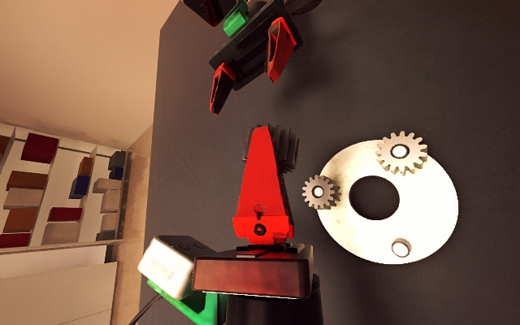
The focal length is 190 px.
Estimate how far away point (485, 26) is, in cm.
19.3
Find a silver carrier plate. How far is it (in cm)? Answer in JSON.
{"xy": [425, 209], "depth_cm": 18.7}
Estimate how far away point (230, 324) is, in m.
0.099
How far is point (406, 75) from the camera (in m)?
0.229
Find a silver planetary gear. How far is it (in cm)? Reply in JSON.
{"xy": [421, 153], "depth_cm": 17.7}
